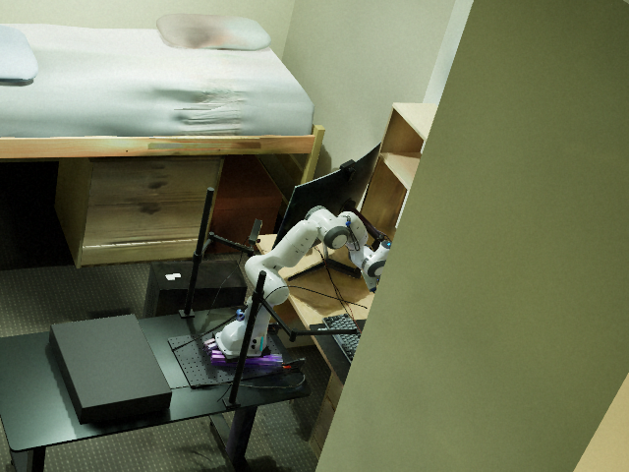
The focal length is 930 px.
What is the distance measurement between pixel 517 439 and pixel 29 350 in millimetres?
2152

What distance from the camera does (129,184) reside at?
17.077 feet

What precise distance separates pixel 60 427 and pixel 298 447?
59.66 inches

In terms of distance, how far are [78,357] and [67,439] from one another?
0.355 metres

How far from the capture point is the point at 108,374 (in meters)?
3.595

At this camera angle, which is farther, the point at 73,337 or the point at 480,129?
the point at 73,337

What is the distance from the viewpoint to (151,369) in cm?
367.2

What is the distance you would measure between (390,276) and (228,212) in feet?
9.694

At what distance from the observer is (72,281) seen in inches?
208.27

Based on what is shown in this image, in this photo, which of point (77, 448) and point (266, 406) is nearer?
point (77, 448)

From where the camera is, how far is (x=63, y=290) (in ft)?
17.092

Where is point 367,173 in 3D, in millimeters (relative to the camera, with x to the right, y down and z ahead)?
(256, -304, 4522)

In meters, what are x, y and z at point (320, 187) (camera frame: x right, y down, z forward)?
(0.029, -0.222, 4.233)

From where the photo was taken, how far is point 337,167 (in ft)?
18.747

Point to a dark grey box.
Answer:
(102,379)

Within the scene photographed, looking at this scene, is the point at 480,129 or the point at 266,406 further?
the point at 266,406

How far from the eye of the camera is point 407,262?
9.016 ft

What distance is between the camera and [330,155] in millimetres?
5786
